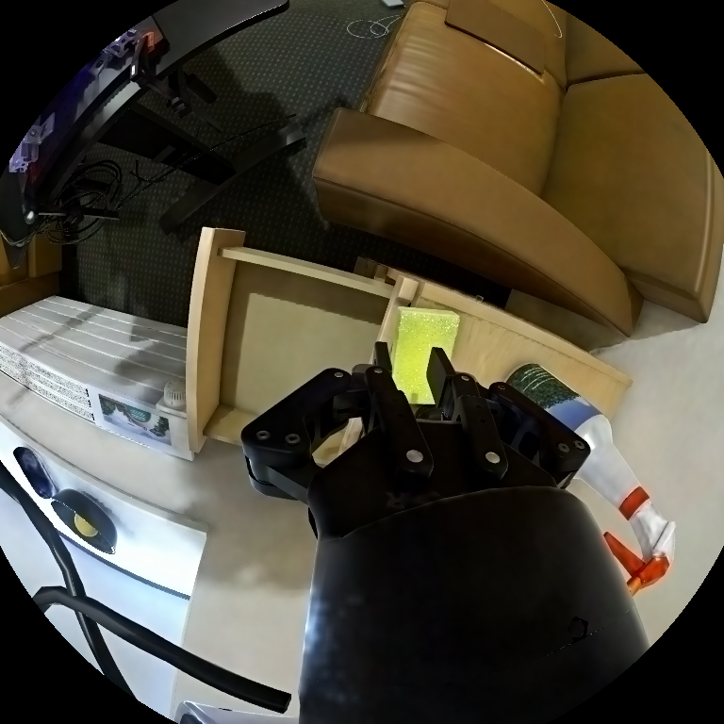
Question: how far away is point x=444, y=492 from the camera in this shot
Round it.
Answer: Depth: 7 cm.

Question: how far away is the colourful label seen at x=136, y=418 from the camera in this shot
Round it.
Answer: Depth: 46 cm.

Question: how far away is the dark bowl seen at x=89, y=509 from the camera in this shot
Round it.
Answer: Depth: 30 cm.

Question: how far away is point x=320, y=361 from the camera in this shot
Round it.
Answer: Depth: 52 cm.

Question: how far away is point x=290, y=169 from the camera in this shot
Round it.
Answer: Depth: 79 cm.

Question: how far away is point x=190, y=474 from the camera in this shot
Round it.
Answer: Depth: 50 cm.

